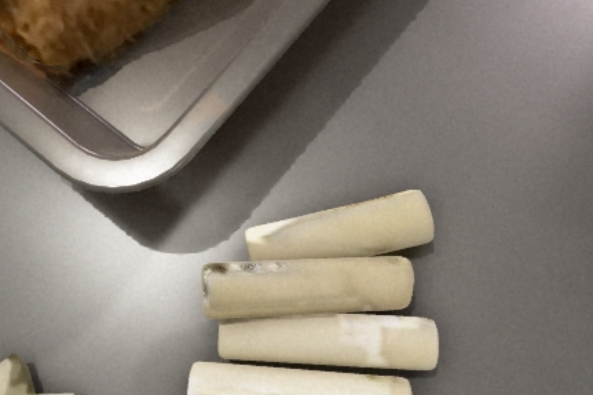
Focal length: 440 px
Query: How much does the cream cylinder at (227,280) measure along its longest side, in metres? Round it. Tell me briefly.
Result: Around 0.08 m long.
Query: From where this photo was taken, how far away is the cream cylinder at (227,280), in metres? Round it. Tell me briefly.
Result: Depth: 0.15 m.
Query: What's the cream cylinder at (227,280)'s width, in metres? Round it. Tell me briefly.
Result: Maybe 0.02 m.
